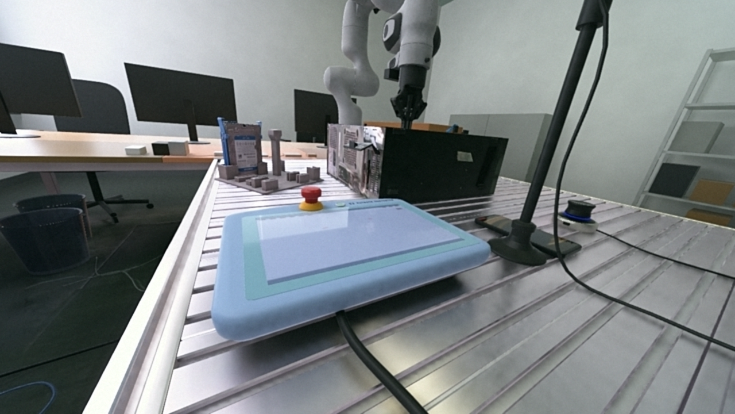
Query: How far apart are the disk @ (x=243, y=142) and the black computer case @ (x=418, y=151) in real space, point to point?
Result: ~48.2 cm
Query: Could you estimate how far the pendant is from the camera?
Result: ~21.9 cm
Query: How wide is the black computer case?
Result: ~17.3 cm
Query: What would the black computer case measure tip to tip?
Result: ~54.6 cm
